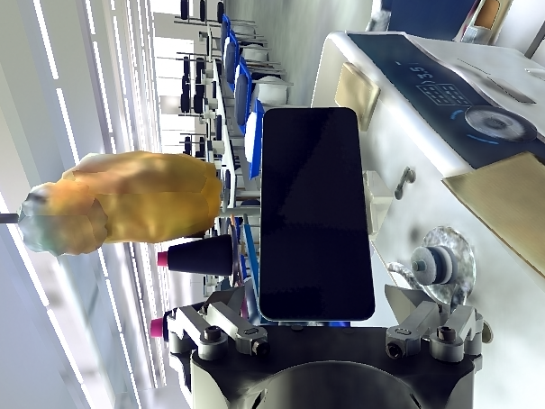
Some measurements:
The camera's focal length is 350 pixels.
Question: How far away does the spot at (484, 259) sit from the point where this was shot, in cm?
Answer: 16.8 cm

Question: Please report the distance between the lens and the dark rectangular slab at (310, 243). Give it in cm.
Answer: 23.5 cm

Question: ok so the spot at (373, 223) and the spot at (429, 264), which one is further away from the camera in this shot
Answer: The spot at (373, 223)

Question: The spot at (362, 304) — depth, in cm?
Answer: 21.9 cm

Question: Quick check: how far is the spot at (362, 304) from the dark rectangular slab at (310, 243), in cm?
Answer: 5.1 cm

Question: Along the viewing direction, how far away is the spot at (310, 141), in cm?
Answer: 26.5 cm

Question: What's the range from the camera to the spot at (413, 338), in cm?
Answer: 11.3 cm

